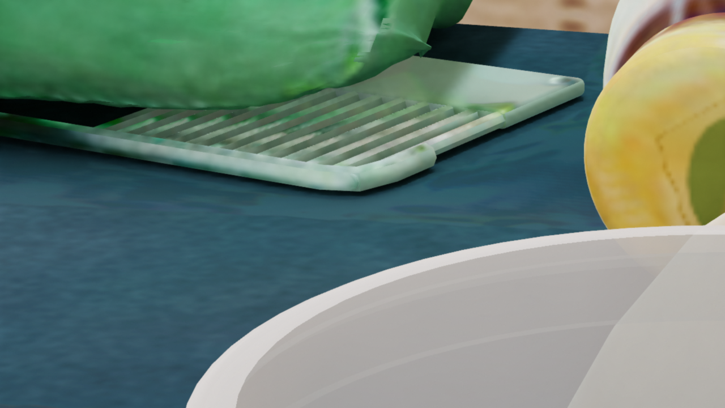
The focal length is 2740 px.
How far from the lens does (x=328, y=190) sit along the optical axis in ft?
1.726

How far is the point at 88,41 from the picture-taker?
539 millimetres

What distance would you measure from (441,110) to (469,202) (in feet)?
0.164

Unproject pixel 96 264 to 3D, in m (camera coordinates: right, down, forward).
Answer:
(-0.047, 0.011, 0.487)

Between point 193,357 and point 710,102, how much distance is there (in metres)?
0.093

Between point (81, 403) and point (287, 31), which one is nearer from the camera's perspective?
point (81, 403)

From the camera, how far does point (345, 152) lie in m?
0.537

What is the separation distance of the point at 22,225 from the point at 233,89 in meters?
0.051

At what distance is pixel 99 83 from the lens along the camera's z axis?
541 millimetres

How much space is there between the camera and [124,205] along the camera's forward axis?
52.0 centimetres

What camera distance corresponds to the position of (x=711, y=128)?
42.0 centimetres

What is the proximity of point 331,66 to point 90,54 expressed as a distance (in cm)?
5.1

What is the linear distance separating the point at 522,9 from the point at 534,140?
0.634m

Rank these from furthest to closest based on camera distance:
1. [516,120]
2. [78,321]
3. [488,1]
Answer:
[488,1], [516,120], [78,321]

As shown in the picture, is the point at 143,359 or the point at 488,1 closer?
the point at 143,359

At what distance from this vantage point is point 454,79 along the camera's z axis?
0.584 metres

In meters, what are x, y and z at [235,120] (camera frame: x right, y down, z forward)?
(-0.026, -0.017, 0.563)

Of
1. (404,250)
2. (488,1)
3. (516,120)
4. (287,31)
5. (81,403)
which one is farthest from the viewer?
(488,1)

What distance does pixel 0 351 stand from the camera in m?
0.447

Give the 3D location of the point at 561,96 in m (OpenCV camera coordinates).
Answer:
(0.042, -0.023, 0.576)

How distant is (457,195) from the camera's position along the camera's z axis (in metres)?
0.521

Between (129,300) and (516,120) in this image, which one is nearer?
(129,300)

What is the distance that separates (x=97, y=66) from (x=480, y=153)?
0.256 feet
